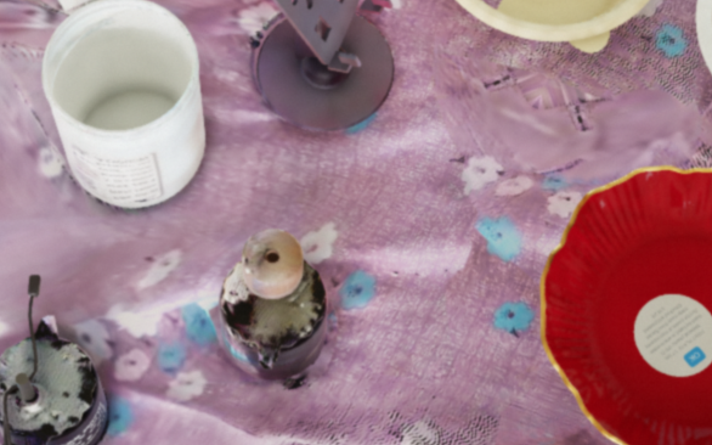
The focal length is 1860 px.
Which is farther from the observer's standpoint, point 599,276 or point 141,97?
point 141,97

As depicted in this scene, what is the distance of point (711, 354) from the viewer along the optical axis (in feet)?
3.268

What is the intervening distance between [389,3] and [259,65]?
101 mm

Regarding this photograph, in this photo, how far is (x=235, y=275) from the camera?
1.046 metres

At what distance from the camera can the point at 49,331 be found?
1.036 metres

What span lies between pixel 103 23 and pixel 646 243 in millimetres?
335

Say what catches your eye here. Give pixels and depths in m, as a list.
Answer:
- red plate (670, 296): 1.007 m
- white plastic jar (116, 54): 1.110 m
- dark grey stand (334, 75): 1.144 m
- beige bowl (574, 16): 1.180 m

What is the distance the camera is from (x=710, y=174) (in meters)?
1.017

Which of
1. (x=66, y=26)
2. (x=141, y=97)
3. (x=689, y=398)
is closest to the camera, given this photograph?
(x=689, y=398)

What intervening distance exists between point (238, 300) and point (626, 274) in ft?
0.706

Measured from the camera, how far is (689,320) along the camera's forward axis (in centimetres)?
100.3

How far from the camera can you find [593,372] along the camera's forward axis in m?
0.981

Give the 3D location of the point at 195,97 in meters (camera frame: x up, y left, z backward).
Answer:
(0.070, 0.091, -1.052)

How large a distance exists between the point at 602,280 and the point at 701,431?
0.319 feet

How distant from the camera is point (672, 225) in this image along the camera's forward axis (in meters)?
1.022

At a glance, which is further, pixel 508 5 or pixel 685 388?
pixel 508 5

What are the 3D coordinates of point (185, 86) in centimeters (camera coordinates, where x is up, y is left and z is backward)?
(8.2, 10.3, -112.4)

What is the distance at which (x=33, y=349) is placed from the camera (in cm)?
102.1
